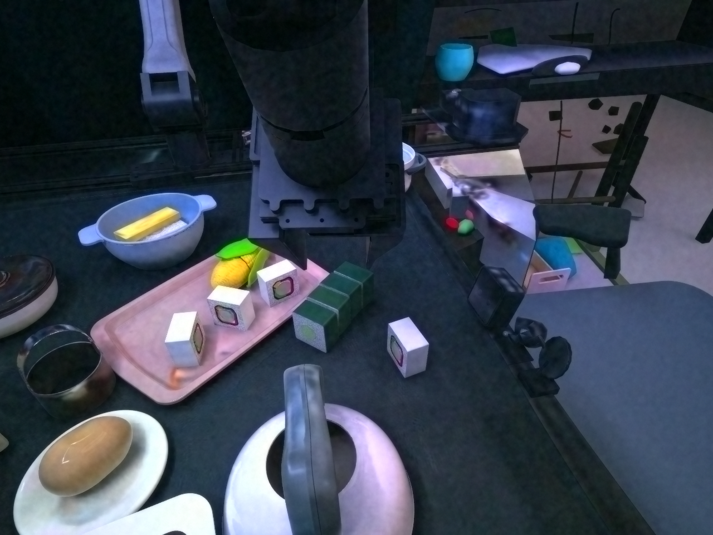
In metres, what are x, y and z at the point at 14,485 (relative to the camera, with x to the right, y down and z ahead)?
(-0.251, 0.160, 0.303)

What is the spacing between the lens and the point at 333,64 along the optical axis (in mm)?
152

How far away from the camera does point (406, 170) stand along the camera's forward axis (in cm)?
61.0

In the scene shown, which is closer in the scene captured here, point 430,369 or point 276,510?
point 276,510

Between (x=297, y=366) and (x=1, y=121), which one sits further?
(x=1, y=121)

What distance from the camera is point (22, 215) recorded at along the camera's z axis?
611 millimetres

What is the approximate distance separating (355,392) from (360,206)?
189mm

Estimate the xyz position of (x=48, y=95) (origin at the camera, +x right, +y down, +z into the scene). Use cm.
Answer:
(-56.4, -31.4, 75.5)

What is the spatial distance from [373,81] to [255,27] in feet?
2.43

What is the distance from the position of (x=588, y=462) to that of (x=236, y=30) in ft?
1.17

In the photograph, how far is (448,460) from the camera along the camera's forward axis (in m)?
0.31

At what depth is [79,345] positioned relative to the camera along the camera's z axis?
0.37 meters

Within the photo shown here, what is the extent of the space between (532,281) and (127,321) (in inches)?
54.05

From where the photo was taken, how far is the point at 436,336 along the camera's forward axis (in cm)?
41.2

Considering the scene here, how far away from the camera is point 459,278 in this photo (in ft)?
1.59

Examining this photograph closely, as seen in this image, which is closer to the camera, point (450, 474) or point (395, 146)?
point (395, 146)

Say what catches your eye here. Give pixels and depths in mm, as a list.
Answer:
- white block (239, 304): 396 mm
- blue grey pot (195, 206): 537 mm

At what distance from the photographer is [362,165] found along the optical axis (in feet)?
0.78
